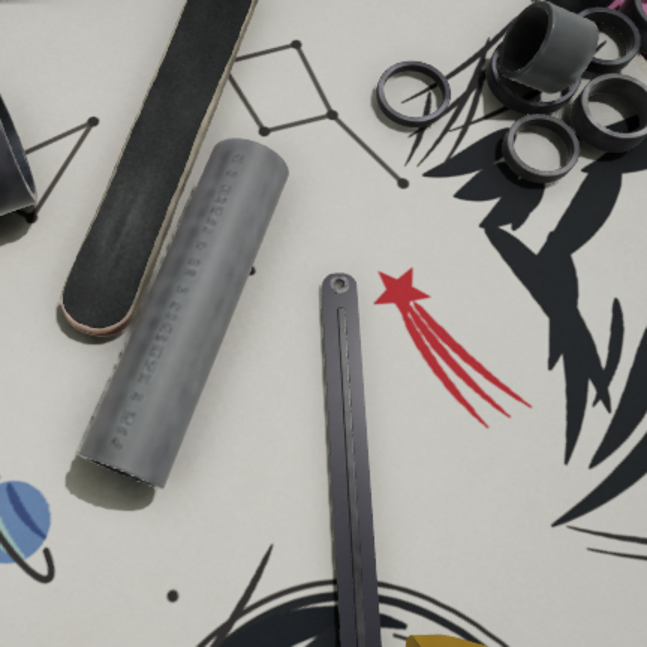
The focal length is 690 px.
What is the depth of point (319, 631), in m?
0.162
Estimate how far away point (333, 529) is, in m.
0.169
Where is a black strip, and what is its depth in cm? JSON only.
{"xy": [342, 400], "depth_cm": 17.6}
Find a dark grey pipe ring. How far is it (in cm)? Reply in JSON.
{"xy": [503, 99], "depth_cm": 20.3}
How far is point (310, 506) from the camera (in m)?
0.170
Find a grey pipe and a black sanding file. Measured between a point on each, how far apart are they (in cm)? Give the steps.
Grey pipe: pixel (180, 312), depth ≈ 16.2 cm
Black sanding file: pixel (186, 90), depth ≈ 20.0 cm
Gap across the image ≈ 6.5 cm
Depth gap = 20.0 - 16.2 = 3.8 cm
Total distance = sqrt(gap across the image^2 + depth gap^2) = sqrt(6.5^2 + 3.8^2) = 7.5 cm
